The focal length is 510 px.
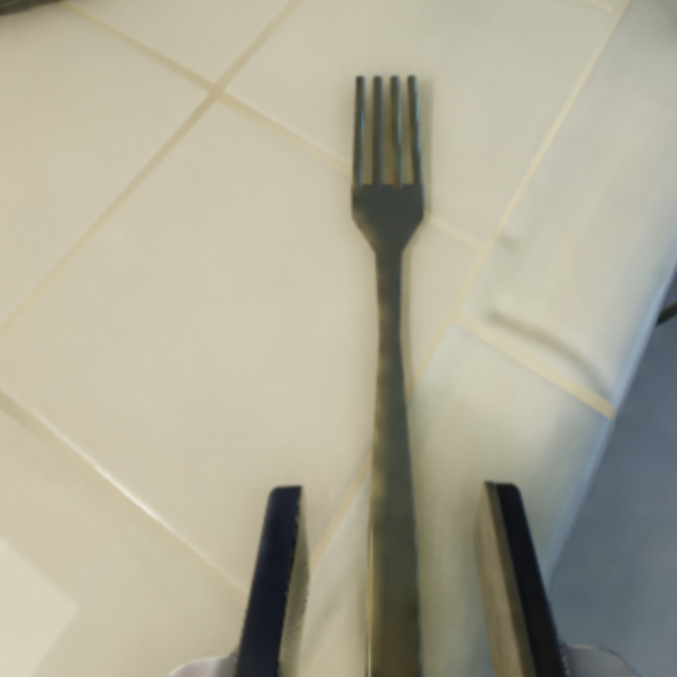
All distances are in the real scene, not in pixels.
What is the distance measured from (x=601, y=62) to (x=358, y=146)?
0.305 feet

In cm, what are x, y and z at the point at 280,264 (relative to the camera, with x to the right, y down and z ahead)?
(-1.7, -2.5, 15.3)

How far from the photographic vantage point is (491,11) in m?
0.162

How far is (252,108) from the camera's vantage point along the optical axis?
162mm

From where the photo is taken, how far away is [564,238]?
0.148 metres

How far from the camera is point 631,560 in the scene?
0.991 meters

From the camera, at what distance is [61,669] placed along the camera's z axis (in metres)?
0.143

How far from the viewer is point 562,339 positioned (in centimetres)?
14.3

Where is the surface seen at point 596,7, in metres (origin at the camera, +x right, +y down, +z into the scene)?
(0.096, -0.123, 0.159)

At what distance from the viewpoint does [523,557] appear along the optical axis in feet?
0.323

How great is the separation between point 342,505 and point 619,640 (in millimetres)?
1058

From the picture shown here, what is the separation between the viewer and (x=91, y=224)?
0.524ft

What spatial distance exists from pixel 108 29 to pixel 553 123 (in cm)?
16.3

